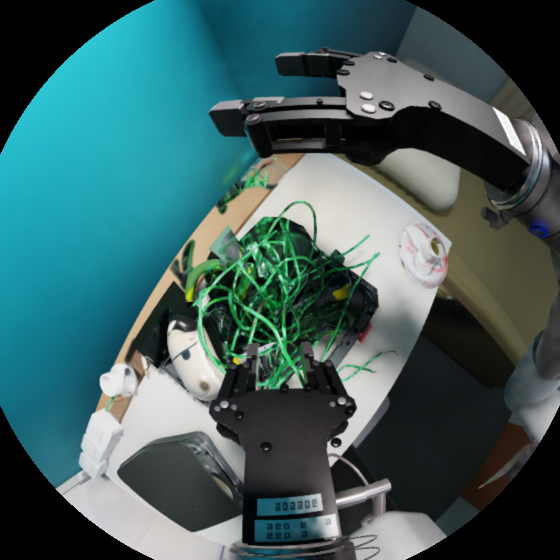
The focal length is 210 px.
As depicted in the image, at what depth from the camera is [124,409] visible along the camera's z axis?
272mm

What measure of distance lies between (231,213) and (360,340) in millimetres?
295

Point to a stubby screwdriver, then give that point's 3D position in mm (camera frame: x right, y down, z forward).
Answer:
(328, 294), at (65, 19, 277)

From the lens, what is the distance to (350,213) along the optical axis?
363 mm

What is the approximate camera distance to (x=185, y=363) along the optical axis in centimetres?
24.1

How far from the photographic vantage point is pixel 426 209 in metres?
0.49

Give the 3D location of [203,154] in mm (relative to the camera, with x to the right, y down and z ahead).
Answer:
(-120, -197, 276)

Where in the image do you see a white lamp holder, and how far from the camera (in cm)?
[427,245], 32.0 cm

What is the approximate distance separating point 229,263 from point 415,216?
0.38 meters

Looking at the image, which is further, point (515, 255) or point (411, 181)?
point (515, 255)

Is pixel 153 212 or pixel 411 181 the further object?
pixel 411 181

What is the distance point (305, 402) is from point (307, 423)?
0.63 inches

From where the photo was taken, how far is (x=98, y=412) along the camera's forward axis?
0.24m

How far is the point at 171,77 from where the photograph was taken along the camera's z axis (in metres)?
0.13

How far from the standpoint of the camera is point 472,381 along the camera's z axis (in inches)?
39.71

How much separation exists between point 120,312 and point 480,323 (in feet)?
3.50

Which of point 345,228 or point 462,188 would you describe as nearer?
point 345,228

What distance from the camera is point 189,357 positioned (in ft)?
0.80

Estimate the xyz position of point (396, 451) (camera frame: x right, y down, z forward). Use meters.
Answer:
(0.776, 1.136, 0.923)
